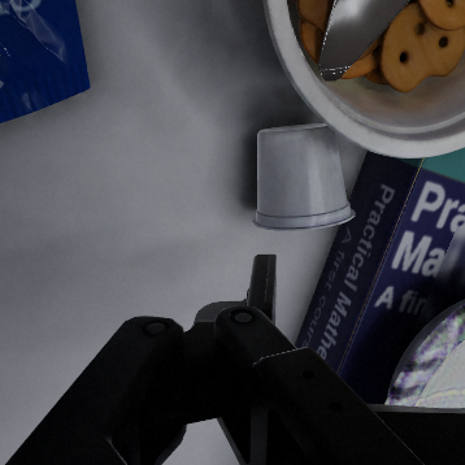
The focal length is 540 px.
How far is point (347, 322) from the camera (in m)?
0.28
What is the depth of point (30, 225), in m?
0.25
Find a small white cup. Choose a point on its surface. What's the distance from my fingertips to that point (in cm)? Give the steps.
Where the fingertips would meet: at (372, 278), depth ~ 17.0 cm
Small white cup: at (287, 199), depth ~ 24.5 cm
Forward = object depth - fingertip depth = 24.5 - 17.0 = 7.5 cm
Right of the fingertips ~ -2.4 cm
Down from the fingertips ~ -2.4 cm
Distance = sqrt(forward**2 + right**2 + down**2) = sqrt(7.5**2 + (-2.4)**2 + (-2.4)**2) = 8.2 cm
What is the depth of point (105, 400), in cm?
9.1
